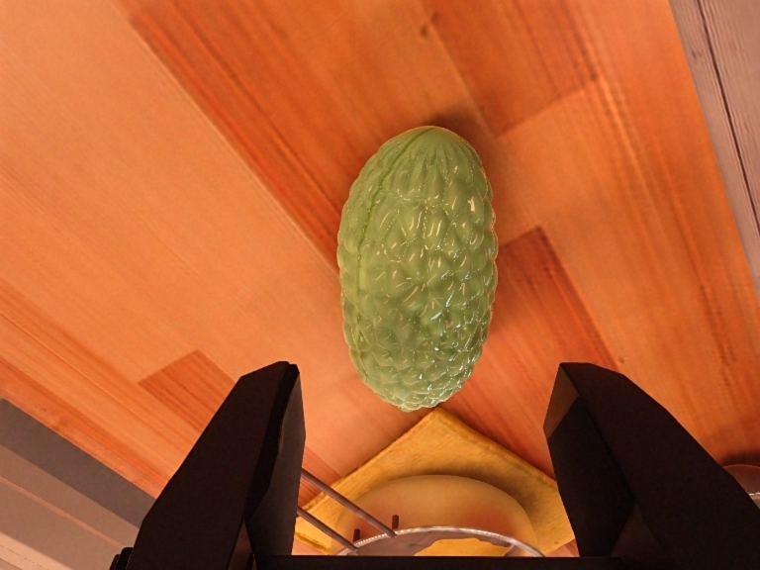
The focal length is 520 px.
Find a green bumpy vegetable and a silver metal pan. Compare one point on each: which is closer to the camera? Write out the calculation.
Green bumpy vegetable: at (433, 188), depth: about 11.1 cm
Silver metal pan: at (461, 511), depth: about 19.5 cm
Depths: 11.1 < 19.5
Closer: green bumpy vegetable
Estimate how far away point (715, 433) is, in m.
0.206
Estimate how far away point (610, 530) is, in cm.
8.0
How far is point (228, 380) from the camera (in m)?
0.191
